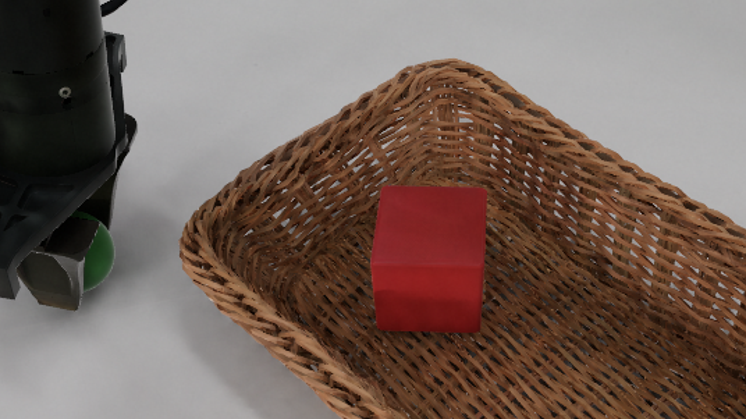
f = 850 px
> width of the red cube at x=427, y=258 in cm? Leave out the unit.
4.9
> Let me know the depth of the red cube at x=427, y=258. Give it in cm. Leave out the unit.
36.7
